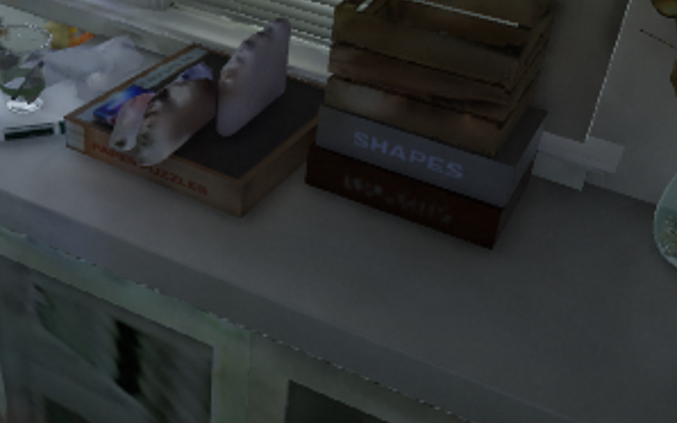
Seen from the camera, the wooden crate located at [394, 48] lies at a depth of 104.2 cm.
The range from the camera to the clear plastic cup located at [26, 64] is 120.5 cm.
Looking through the camera, the brown box located at [378, 180] is about 113.0 cm away.
From the viewpoint of this photo, the spot at [80, 155] is 118.4 cm away.
The distance between the lens and the grey box located at [496, 176] is 106.1 cm.
The spot at [282, 346] appears at a camera distance of 106.8 cm.
